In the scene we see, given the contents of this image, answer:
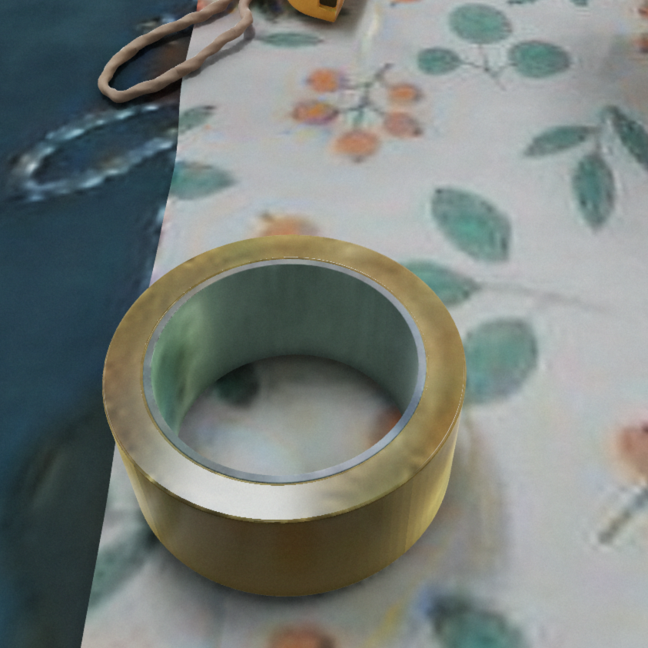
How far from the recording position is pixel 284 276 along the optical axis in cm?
26.9

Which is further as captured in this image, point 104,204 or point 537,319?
point 104,204

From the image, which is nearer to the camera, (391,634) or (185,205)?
(391,634)

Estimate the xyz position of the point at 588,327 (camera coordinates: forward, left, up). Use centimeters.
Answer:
(30.4, -9.3, -0.1)

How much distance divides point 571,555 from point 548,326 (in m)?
0.087

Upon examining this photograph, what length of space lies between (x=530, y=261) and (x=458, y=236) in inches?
1.14

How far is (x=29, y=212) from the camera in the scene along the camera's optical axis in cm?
35.1

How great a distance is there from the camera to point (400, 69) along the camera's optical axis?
0.407 meters

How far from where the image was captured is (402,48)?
0.419 m

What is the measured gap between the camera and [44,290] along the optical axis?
323 mm

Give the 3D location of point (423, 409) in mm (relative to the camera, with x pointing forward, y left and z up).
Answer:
(229, -26, -23)

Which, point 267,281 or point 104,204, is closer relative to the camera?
point 267,281

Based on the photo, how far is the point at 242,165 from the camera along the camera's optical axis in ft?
1.195

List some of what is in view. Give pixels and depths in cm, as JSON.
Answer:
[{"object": "tape measure cord", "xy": [181, 72], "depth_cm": 40.3}]

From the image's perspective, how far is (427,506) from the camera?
0.789 feet

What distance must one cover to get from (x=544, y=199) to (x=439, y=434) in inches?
6.20

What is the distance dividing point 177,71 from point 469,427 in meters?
0.224

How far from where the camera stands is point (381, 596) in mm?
242
